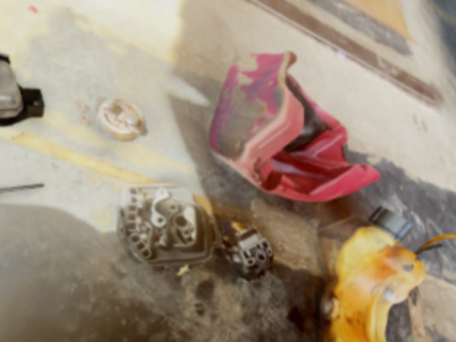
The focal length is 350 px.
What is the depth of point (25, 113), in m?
0.397
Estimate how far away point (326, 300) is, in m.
0.482
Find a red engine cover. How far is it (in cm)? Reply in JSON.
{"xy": [306, 149], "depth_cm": 54.7}
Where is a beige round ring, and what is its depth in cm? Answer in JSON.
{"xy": [116, 119], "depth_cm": 43.3}
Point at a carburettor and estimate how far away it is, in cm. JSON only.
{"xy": [250, 260], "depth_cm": 42.9}
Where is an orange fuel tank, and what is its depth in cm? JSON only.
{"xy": [352, 244], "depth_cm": 46.5}
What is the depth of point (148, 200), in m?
0.401
